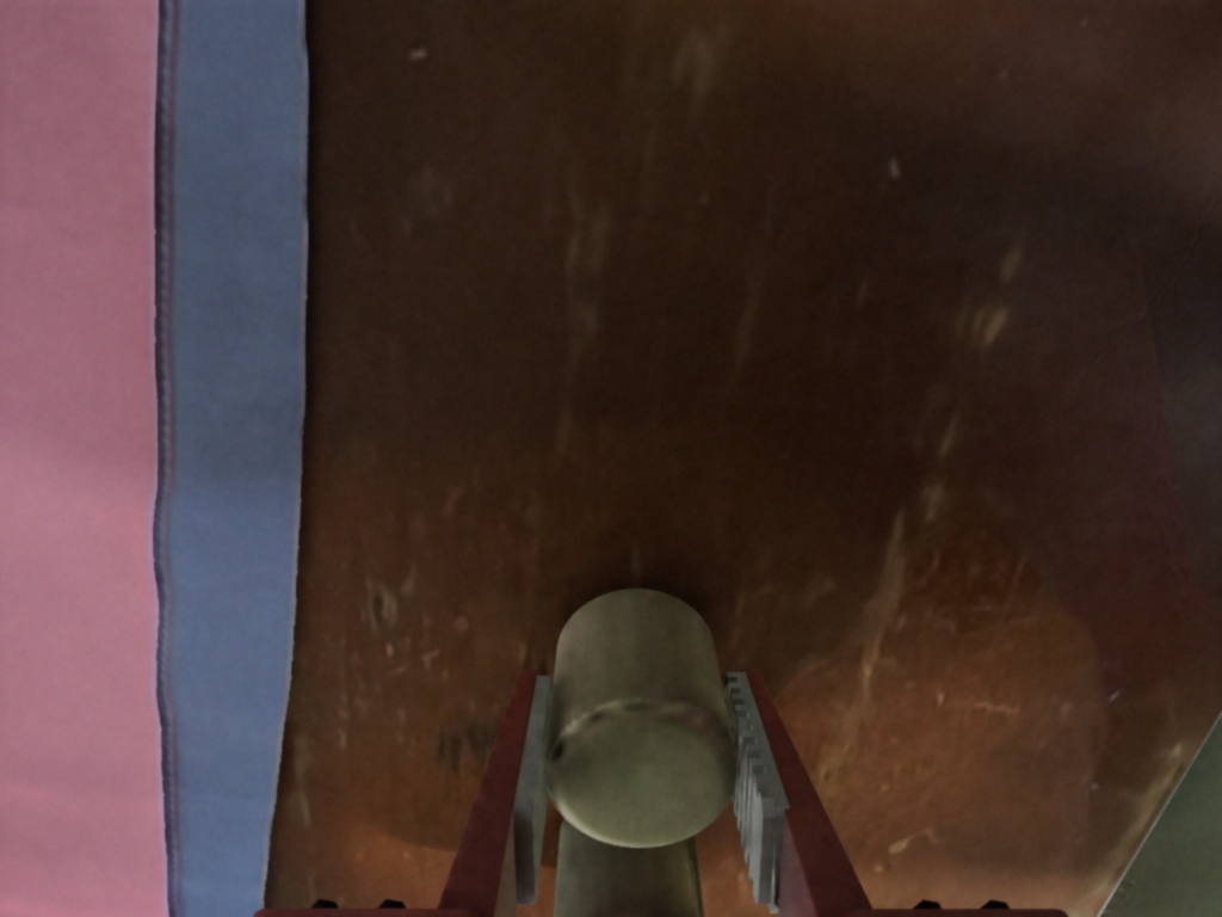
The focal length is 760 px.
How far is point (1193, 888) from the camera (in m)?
1.360
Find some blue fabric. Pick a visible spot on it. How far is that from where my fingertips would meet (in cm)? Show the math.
Where the fingertips would meet: pixel (638, 712), depth ≈ 15.9 cm
Blue fabric: pixel (240, 51), depth ≈ 14.1 cm
Ahead = object depth - fingertip depth = 14.1 - 15.9 = -1.8 cm
Right of the fingertips ≈ -7.4 cm
Down from the fingertips ≈ -12.8 cm
Distance = sqrt(ahead^2 + right^2 + down^2) = sqrt((-1.8)^2 + (-7.4)^2 + (-12.8)^2) = 14.9 cm
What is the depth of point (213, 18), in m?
0.139
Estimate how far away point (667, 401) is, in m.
0.168
